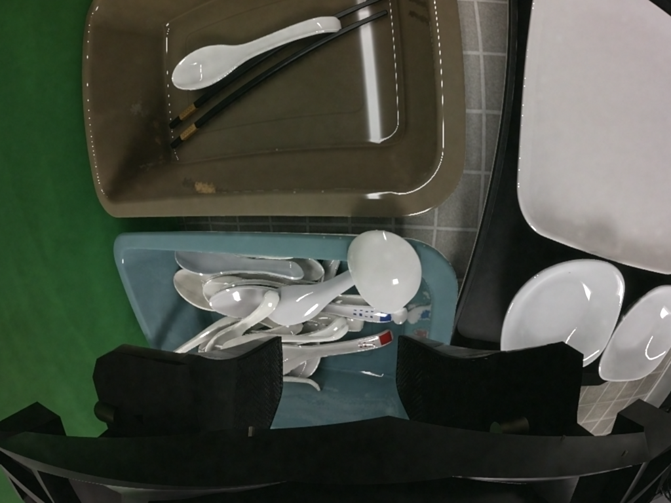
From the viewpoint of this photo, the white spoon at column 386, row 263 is 13.6 cm away.
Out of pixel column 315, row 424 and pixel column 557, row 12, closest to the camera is pixel column 557, row 12.
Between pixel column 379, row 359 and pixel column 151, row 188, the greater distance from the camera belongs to pixel column 379, row 359.
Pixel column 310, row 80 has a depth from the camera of 20.2 cm.
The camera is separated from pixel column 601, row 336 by 18.6 cm.
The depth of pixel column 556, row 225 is 17.5 cm.
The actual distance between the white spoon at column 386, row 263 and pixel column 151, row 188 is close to 20.6 cm.
